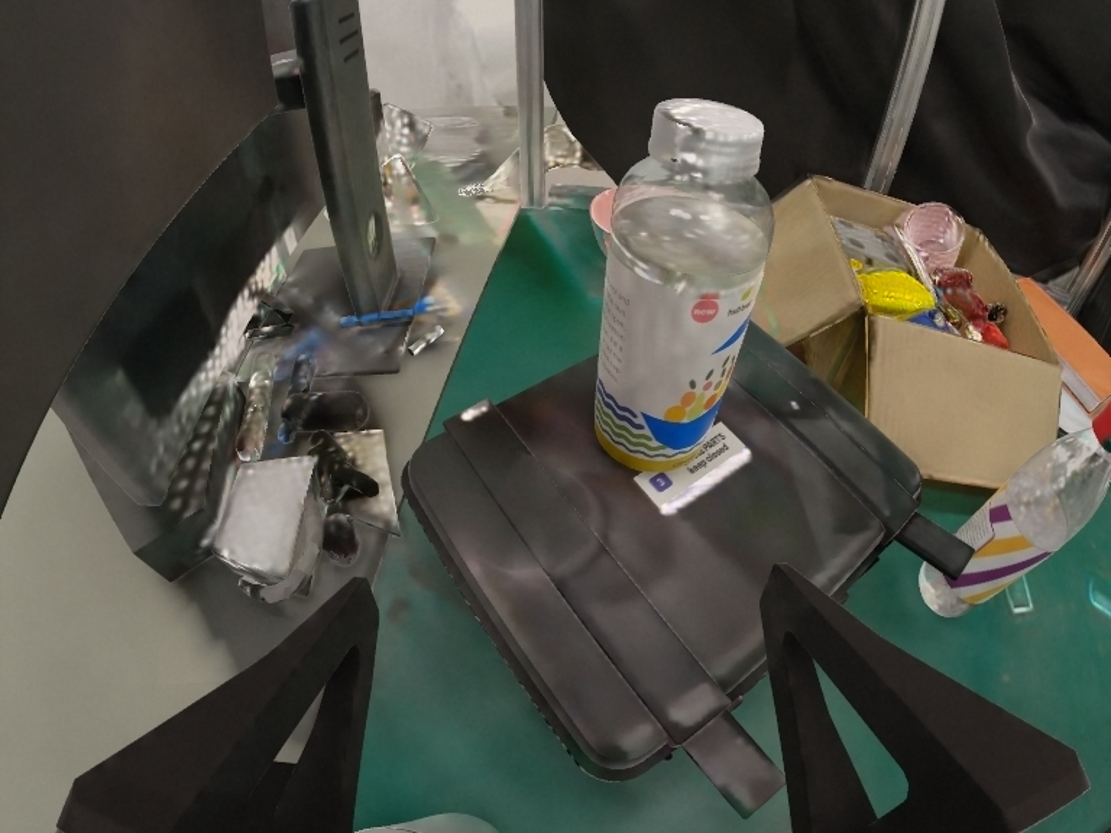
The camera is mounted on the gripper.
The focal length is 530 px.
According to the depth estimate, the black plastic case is 0.232 meters from the camera.
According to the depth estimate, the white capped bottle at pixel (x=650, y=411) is 0.238 meters from the camera.
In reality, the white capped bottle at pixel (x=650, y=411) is 0.061 meters wide.
